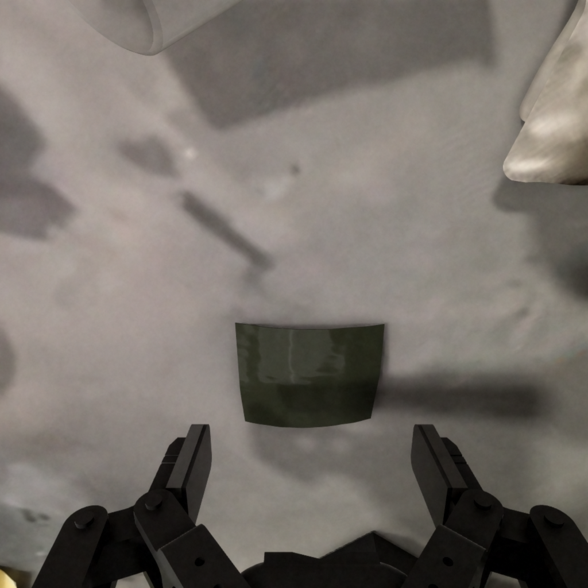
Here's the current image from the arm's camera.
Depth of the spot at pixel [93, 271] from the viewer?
17.8 cm
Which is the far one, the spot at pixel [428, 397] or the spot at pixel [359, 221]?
The spot at pixel [428, 397]
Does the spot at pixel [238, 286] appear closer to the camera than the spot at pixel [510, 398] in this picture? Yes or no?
Yes
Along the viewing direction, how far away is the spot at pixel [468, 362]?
20.7 cm
